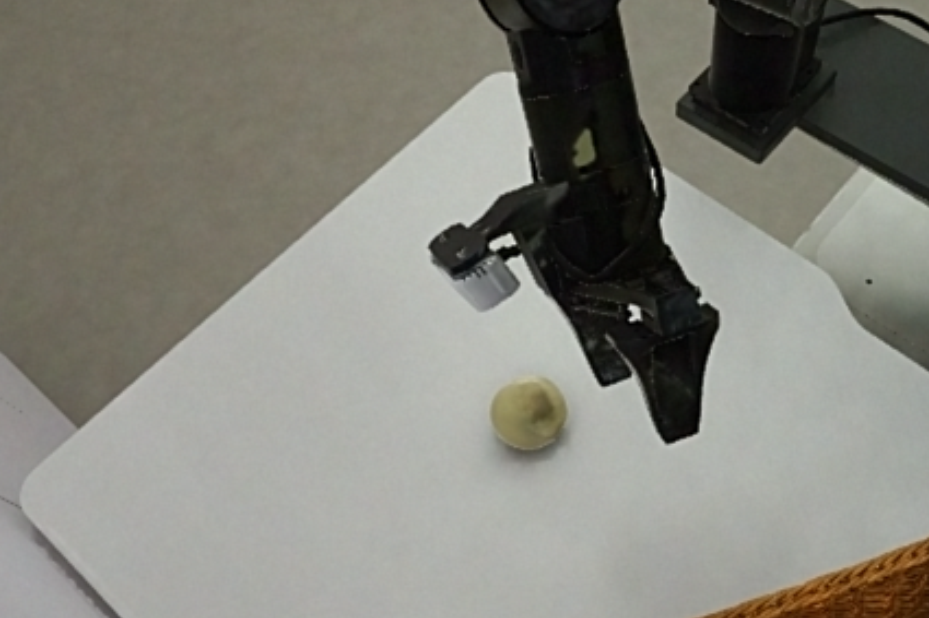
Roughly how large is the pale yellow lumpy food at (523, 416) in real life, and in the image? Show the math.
True size ≈ 5.8 cm
Opposite edges: (502, 438), (554, 386)
Size in the image = √((554 - 502)² + (438 - 386)²) = 74 px
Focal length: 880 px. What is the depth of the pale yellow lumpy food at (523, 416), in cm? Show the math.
Distance = focal length · true size / size in the image = 880 · 5.8 / 74 = 69.0 cm
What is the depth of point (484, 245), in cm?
41.0
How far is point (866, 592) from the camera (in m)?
0.584
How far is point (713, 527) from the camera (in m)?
0.679
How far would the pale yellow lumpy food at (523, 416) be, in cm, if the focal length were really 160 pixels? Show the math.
Distance = focal length · true size / size in the image = 160 · 5.8 / 74 = 12.5 cm
